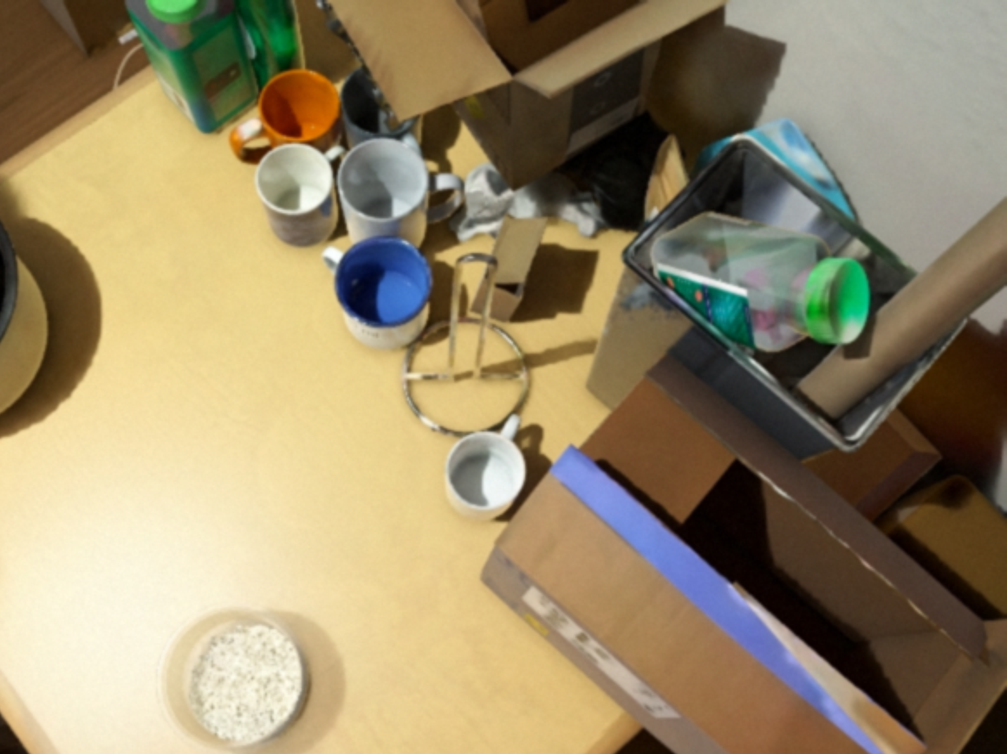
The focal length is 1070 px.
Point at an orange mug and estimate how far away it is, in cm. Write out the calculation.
Pixel: (292, 120)
Edge pixels: (244, 121), (341, 106)
Size in pixels = sqrt((341 - 244)**2 + (121 - 106)**2) = 98 px
True size ~ 10.1 cm
Depth = focal length * true size / size in pixels = 1070 * 10.1 / 98 = 110.3 cm
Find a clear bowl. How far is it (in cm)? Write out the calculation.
Pixel: (177, 711)
Edge pixels: (156, 679), (308, 679)
Size in pixels = 308 - 156 = 152 px
True size ~ 13.8 cm
Depth = focal length * true size / size in pixels = 1070 * 13.8 / 152 = 97.1 cm
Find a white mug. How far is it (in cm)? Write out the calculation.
Pixel: (368, 293)
Edge pixels: (367, 237), (406, 344)
Size in pixels = sqrt((406 - 367)**2 + (344 - 237)**2) = 114 px
True size ~ 12.1 cm
Depth = focal length * true size / size in pixels = 1070 * 12.1 / 114 = 113.6 cm
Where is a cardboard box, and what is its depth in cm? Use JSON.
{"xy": [718, 581], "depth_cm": 76.9}
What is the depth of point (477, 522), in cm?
109.9
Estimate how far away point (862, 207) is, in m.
0.98
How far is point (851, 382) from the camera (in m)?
0.81
